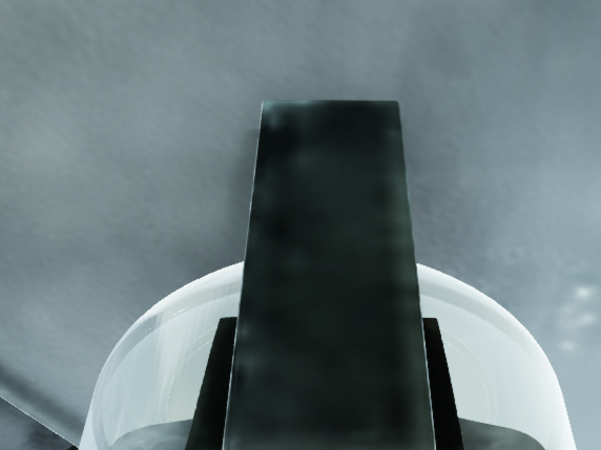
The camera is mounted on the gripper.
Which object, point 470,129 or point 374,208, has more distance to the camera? point 470,129
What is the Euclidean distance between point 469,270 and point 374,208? 4.2in
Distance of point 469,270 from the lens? 9.3in
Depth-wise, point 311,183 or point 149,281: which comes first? point 311,183
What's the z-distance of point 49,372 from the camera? 10.7in
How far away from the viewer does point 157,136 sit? 8.4in
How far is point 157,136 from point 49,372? 3.9in
